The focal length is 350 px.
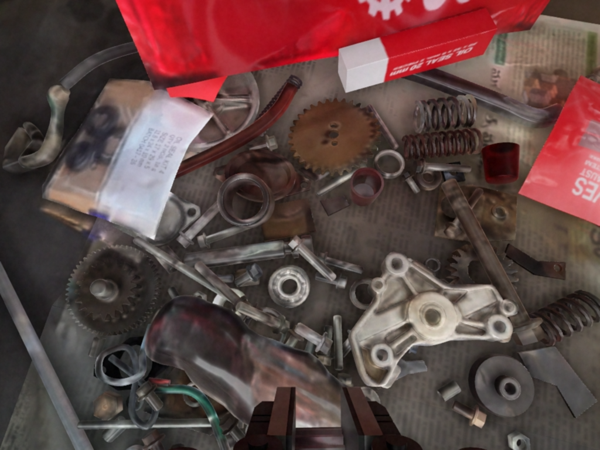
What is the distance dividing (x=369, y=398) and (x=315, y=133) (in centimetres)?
19.2

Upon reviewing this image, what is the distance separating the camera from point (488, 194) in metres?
0.26

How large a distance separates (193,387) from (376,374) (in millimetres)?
114

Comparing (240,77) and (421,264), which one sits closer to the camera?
(421,264)

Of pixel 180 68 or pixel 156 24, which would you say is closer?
pixel 156 24

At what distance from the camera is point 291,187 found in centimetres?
26.2

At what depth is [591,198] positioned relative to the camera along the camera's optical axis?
0.820 feet

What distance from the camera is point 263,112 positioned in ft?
0.92

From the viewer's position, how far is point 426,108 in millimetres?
261

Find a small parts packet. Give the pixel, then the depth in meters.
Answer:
(139,125), 0.264 meters

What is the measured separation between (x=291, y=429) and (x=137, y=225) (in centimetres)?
19.5

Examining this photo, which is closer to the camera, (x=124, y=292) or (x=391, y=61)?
(x=124, y=292)

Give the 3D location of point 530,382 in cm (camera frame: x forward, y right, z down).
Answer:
(22.2, 14.4, 9.8)

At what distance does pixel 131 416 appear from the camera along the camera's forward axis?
0.22 meters

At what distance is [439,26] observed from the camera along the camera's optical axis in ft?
0.87

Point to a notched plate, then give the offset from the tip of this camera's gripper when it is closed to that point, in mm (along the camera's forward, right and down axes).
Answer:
(573,391), offset (102, 167, 37)

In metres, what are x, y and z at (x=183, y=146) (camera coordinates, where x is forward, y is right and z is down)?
(0.256, -0.085, -0.057)

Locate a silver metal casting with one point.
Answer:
[418,314]

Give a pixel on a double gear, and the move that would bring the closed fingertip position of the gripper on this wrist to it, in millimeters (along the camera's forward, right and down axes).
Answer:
[111,285], offset (107, -129, -29)

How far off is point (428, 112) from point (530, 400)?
0.20 metres

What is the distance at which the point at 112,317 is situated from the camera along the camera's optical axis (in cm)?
23.9
